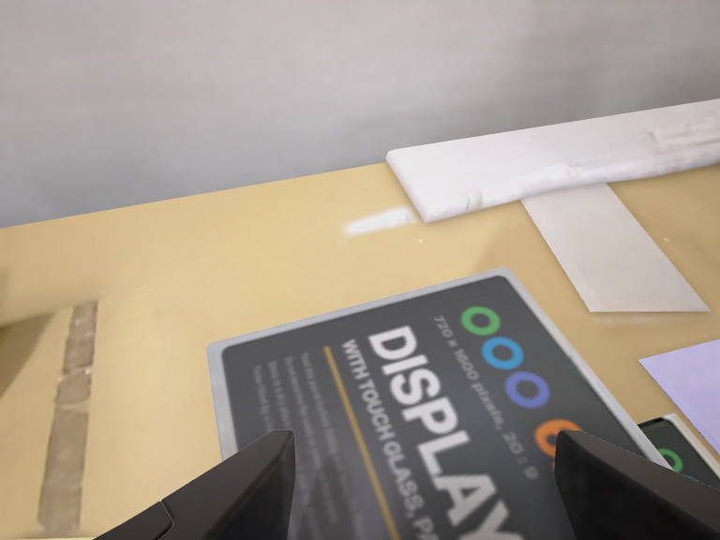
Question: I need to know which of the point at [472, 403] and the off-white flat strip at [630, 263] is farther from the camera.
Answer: The off-white flat strip at [630, 263]

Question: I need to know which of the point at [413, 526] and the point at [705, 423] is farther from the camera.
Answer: The point at [705, 423]

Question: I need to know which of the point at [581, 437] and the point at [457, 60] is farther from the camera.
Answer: The point at [457, 60]

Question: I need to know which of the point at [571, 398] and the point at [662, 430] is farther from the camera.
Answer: The point at [662, 430]

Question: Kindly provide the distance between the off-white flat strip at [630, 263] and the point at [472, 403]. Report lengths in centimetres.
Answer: 38.7 centimetres

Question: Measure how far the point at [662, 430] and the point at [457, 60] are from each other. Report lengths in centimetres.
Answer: 53.4 centimetres

